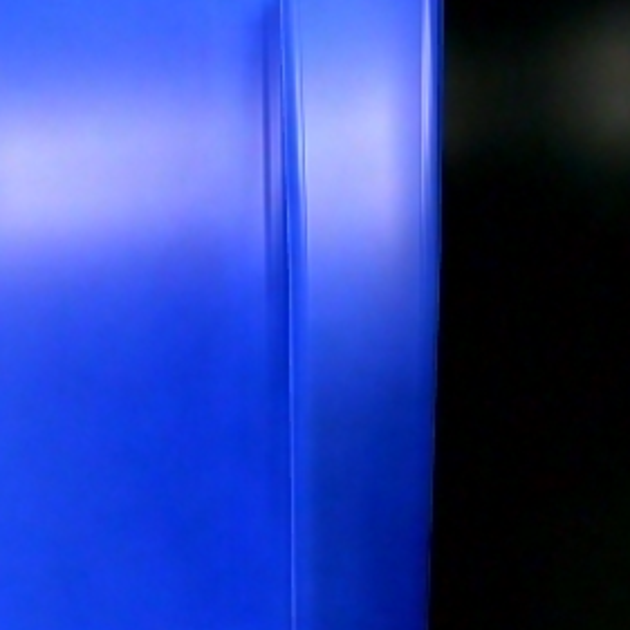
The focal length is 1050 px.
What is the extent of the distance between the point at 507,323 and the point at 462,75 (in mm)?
70

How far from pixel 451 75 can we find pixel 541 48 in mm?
23

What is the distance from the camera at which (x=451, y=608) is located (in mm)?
325

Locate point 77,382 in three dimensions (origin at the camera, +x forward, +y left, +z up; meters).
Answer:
(0.165, 0.037, -0.010)

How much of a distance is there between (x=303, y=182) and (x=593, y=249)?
0.186 metres

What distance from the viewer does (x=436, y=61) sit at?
103mm

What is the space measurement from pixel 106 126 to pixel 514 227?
0.512 ft

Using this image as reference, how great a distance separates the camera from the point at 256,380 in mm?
160

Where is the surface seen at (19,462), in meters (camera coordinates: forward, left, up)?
(0.172, 0.048, -0.024)

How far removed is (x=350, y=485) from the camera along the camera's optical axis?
122 mm

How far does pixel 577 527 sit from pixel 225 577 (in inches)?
6.47

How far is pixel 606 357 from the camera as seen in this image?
29.0 centimetres

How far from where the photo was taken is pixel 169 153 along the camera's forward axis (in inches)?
5.85

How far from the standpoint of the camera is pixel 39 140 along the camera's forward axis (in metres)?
0.151

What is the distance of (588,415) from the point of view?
0.975 feet

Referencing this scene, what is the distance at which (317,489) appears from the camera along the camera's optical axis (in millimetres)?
123

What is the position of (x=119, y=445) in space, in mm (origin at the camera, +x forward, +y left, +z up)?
(168, 31, -20)

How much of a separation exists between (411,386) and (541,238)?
17.4 cm
